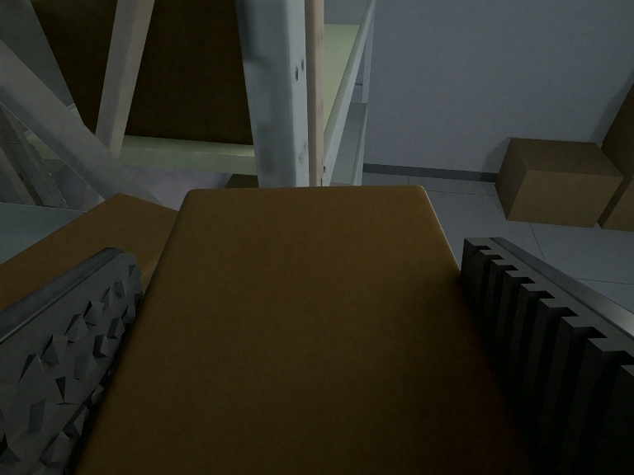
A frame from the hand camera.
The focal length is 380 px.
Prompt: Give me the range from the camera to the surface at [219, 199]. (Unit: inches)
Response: 3.3in from the camera.

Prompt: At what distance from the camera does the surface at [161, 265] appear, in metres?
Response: About 0.069m.

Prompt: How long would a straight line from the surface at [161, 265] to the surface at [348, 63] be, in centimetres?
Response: Looks like 72.4cm.

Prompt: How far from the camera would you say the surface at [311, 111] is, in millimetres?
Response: It's 330mm away.

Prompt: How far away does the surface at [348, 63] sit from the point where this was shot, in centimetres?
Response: It's 70.6cm away.

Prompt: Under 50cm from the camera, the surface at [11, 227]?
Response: Yes

